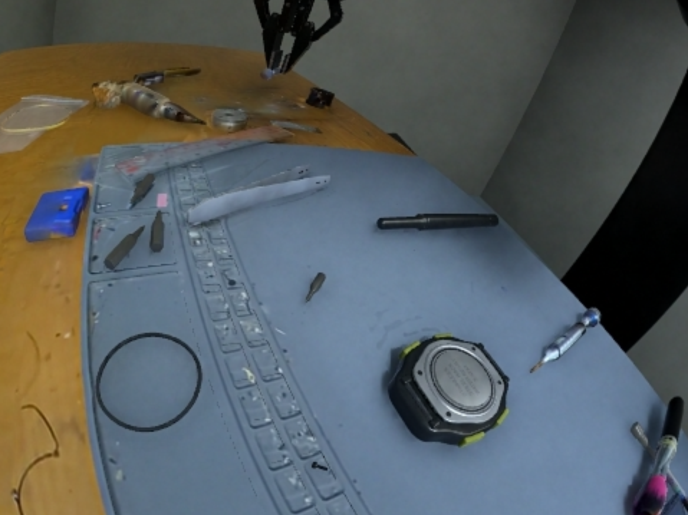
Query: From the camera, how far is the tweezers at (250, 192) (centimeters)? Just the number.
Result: 16.0
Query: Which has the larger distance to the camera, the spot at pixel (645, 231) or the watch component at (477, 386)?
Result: spot at pixel (645, 231)
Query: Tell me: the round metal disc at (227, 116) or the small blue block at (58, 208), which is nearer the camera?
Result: small blue block
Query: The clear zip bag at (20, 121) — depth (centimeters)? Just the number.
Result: 15.9
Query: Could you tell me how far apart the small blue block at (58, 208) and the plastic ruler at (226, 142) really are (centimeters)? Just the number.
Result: 12.4
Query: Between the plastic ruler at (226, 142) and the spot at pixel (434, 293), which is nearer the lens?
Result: spot at pixel (434, 293)
